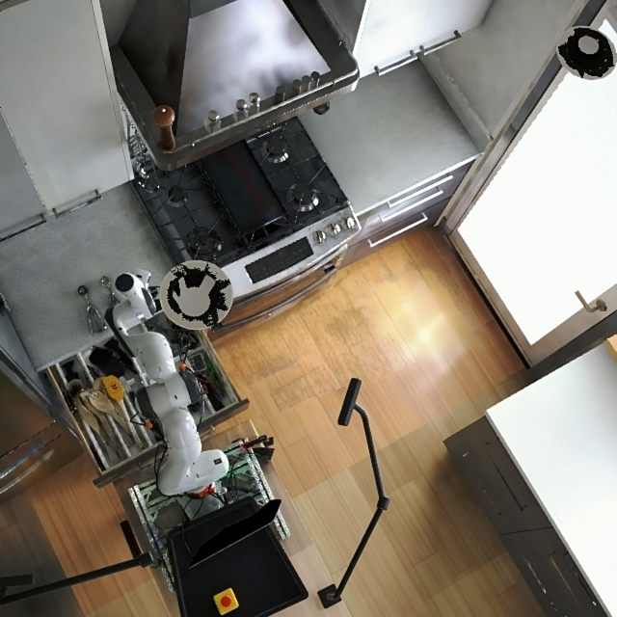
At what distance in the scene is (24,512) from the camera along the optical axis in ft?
12.97

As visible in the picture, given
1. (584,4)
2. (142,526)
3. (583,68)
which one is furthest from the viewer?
(142,526)

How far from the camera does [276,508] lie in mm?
3063

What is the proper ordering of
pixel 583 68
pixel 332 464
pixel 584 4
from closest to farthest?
pixel 583 68 → pixel 584 4 → pixel 332 464

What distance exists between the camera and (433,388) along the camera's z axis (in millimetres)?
4343

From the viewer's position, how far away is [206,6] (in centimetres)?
249.1

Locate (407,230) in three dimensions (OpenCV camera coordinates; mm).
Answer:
(516, -405, 4410)

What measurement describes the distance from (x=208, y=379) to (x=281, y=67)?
4.370 ft

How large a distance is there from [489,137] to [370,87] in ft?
1.91

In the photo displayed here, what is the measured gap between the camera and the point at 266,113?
2788 mm

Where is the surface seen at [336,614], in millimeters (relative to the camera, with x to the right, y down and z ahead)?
(108, 1166, 3216)

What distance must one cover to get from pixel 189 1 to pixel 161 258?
1252 millimetres

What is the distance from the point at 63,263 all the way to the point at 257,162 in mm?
898

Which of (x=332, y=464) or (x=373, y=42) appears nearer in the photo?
(x=373, y=42)

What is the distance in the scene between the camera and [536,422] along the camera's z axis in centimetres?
339.9

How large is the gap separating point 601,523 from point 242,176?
2.00 m

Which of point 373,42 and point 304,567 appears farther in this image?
point 304,567

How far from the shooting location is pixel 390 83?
381.3 centimetres

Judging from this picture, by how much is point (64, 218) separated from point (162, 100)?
3.142 ft

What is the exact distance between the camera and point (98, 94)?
2.43 m

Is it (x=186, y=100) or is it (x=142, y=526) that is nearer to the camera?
(x=186, y=100)

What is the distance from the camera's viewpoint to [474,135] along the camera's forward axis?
374.0cm

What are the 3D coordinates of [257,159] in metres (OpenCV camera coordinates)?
(-0.220, -0.647, 3.669)
